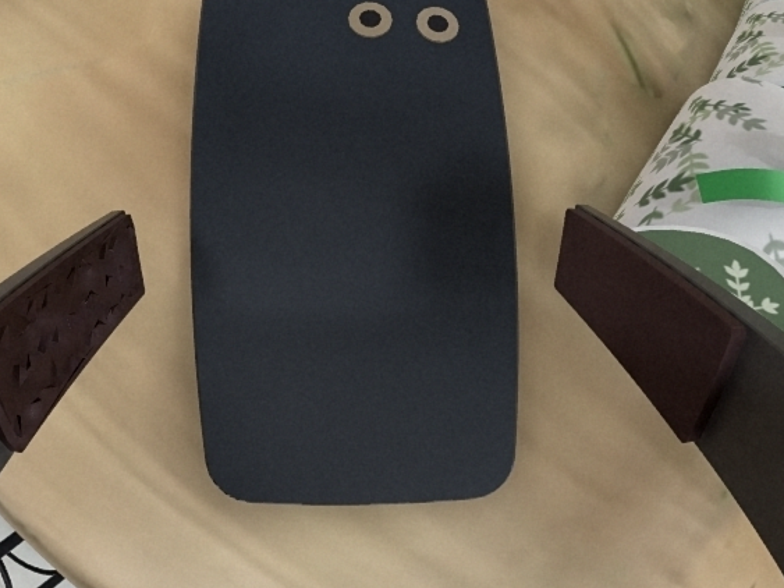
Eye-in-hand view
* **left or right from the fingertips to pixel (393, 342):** right
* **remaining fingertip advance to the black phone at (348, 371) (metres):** 0.005
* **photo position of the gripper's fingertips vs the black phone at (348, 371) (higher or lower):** higher
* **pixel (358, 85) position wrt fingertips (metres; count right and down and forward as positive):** (0.002, -0.033, 0.037)
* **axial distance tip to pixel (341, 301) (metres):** 0.013
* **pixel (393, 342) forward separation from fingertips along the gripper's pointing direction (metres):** 0.009
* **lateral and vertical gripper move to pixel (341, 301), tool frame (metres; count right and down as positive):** (-0.002, 0.019)
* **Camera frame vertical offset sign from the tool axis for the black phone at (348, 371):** down
